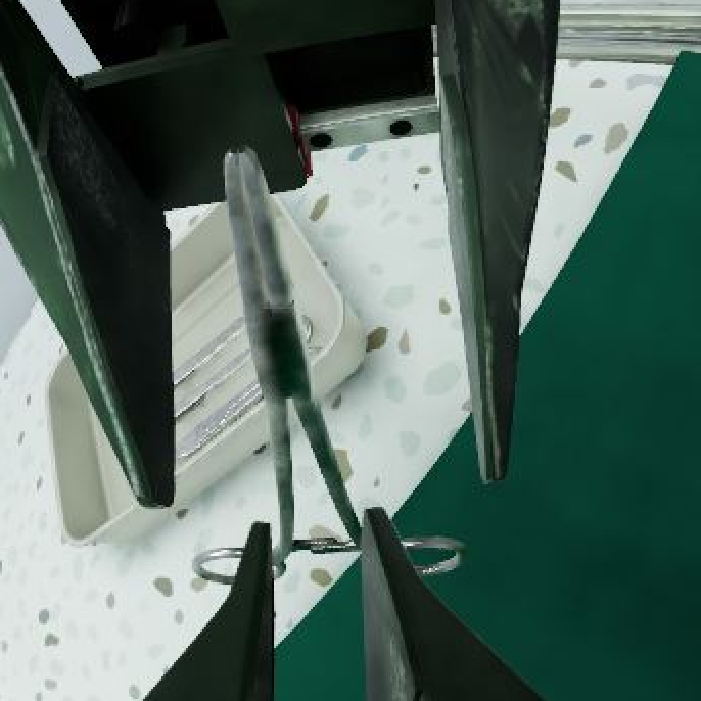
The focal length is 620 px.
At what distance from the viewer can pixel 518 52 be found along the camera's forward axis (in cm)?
8.2

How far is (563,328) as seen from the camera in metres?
0.278

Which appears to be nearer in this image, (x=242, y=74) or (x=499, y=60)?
(x=499, y=60)

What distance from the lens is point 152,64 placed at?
0.111 metres

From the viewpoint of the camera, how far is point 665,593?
0.698ft

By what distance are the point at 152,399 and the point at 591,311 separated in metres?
0.213

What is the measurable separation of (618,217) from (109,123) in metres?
0.241

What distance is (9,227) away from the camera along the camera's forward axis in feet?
0.320

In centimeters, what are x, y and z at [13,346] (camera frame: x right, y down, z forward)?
(-35.7, 0.8, 59.9)

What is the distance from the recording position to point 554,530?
0.814 feet

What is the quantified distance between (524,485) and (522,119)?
0.205 metres

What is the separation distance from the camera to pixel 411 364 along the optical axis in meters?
0.323

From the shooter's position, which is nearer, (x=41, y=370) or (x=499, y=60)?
(x=499, y=60)

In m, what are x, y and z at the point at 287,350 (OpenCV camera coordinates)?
(-0.008, 0.000, 0.083)

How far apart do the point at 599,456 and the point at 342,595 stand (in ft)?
0.438

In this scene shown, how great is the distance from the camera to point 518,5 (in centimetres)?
7.7

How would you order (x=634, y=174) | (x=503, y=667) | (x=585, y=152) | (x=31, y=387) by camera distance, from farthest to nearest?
1. (x=31, y=387)
2. (x=585, y=152)
3. (x=634, y=174)
4. (x=503, y=667)
